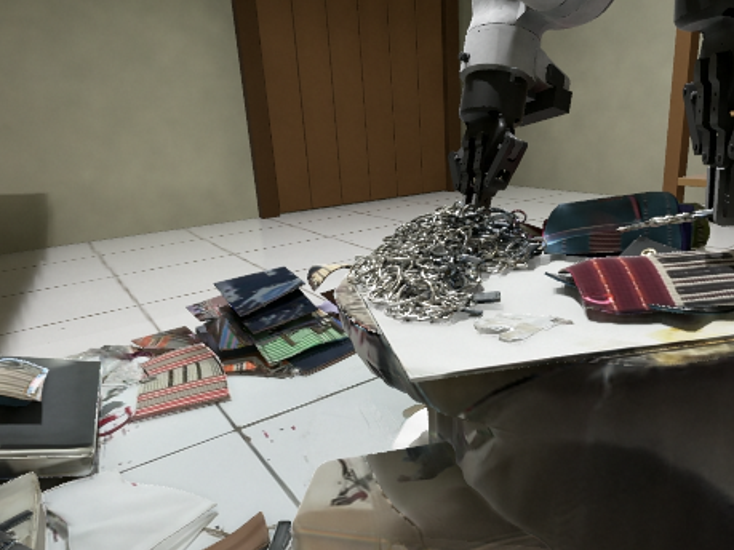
Camera-to-white cloth scrap seen at 106,525 range? Answer in a sentence.
Answer: The white cloth scrap seen at 106,525 sits about 18.6 in away.
I'd like the distance from the camera to the small whitish scrap seen at 517,331. Tell me briefly.
Answer: The depth is 12.6 in.
Range to the surface at 621,546? Tell me briefly.
Answer: 12.5 in, roughly.
Say which is more distant from the camera: the surface at 303,326 or the surface at 130,499. Tell me briefly.
Answer: I'd go with the surface at 303,326.
What's the distance from my viewpoint to the surface at 698,336? Tell me briefly.
Answer: Depth: 11.7 in.
For this image, is the surface at 117,138 less than 180 in away from the camera?
Answer: Yes
What's the length of the vector from the surface at 130,499 to the white cloth scrap seen at 106,525? Tell me briefly.
Answer: I'd say 1.4 in.
Estimate how far the surface at 606,127 lies from the surface at 63,104 in the physical scene. Tell me briefly.
Answer: Roughly 77.1 in in a straight line.
